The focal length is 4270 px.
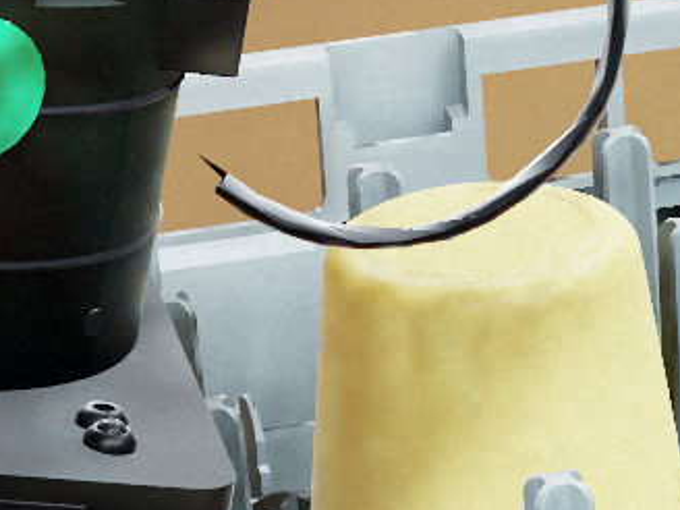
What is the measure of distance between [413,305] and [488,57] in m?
0.187

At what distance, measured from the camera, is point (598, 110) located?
0.486 m

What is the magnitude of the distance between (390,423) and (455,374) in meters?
0.017

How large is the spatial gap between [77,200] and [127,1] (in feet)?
0.076

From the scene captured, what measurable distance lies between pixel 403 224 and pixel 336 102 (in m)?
0.159

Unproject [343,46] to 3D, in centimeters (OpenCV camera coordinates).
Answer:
(0.1, -4.5, 93.3)

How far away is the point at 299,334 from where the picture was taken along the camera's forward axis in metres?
0.942

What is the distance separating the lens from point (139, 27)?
47.4 centimetres

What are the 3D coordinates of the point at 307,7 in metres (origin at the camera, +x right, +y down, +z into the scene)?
(-0.008, -0.064, 1.096)

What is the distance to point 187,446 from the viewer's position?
474mm

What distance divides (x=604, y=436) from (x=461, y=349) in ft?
0.105

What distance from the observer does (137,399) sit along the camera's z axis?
485mm

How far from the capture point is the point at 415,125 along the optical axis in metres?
0.944

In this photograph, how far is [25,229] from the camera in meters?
0.473

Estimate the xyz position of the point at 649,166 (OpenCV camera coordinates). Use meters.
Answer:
(0.064, -0.018, 0.886)

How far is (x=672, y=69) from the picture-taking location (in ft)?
3.667

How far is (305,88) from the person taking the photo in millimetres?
927

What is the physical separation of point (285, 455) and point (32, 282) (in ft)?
1.562
